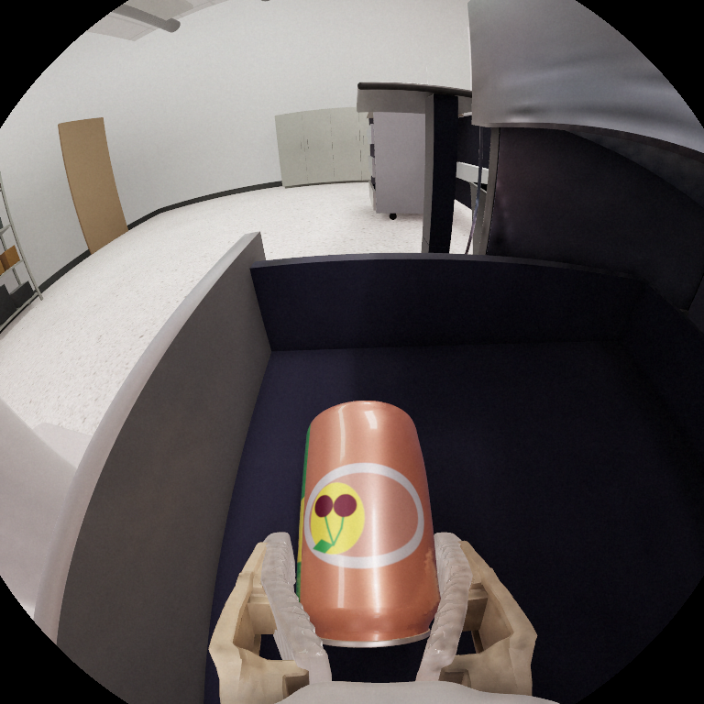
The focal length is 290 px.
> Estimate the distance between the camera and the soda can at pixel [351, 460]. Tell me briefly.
It's about 121 millimetres away.
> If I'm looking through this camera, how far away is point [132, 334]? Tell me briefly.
About 1018 millimetres from the camera.
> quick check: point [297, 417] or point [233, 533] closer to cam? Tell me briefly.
It's point [233, 533].
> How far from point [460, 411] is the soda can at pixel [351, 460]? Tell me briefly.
Roughly 148 millimetres.
